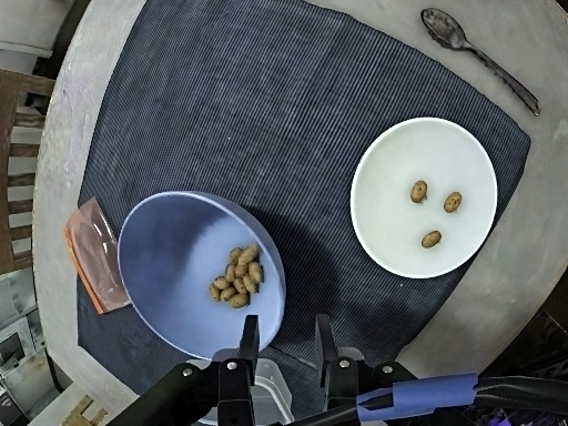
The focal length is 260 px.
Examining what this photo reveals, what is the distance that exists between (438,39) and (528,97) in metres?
0.109

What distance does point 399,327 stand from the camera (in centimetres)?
23.6

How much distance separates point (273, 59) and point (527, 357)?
20.97 inches

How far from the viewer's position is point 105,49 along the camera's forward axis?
0.233 metres

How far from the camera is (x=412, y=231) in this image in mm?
209

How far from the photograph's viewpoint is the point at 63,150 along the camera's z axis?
280 millimetres

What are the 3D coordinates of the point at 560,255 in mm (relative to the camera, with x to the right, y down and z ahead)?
(329, 51, 181)

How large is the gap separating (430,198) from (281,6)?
22.0cm

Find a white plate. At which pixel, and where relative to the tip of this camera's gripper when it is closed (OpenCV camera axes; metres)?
(446, 155), offset (0.135, -0.116, 0.045)

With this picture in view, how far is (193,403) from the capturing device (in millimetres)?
87

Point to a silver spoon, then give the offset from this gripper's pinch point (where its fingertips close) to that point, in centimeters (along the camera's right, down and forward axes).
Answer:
(443, 27), offset (14.3, -23.7, 2.1)

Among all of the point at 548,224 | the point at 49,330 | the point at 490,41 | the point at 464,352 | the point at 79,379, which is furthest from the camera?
the point at 79,379

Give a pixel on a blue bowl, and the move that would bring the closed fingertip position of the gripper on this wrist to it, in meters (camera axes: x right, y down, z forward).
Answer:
[163,273], offset (-0.124, -0.006, 0.099)

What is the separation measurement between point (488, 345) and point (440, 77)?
12.16 inches

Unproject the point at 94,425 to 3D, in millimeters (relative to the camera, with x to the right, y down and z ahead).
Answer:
(-597, 671, 470)

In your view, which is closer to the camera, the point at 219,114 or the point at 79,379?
the point at 219,114

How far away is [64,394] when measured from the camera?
835mm

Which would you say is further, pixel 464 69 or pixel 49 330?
pixel 49 330

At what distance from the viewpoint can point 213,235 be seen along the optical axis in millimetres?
245

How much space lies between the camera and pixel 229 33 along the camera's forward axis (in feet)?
0.670
